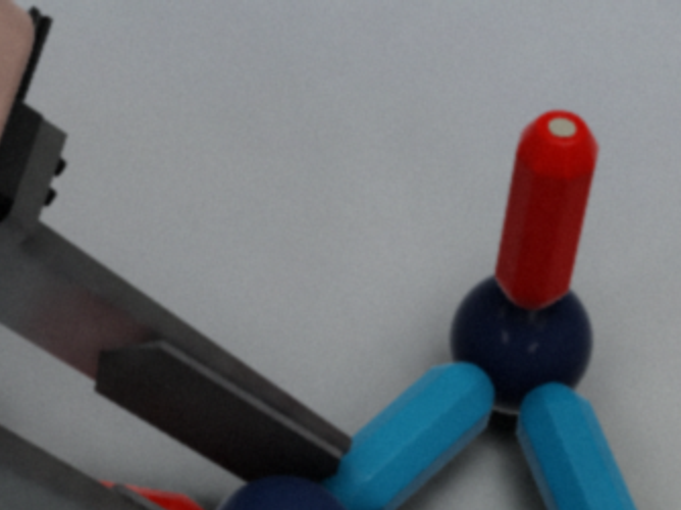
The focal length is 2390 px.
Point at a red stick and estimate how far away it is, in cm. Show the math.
Pixel: (545, 200)
Edges: (507, 202), (584, 218)
Apparent span = √((584 - 507)² + (218 - 202)²) = 79 px
Actual span ≈ 1.7 cm
Depth = focal length × actual span / apparent span = 2390 × 1.7 / 79 = 51.4 cm
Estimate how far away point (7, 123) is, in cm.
47.1
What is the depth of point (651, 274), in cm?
60.1
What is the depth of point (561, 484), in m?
0.531
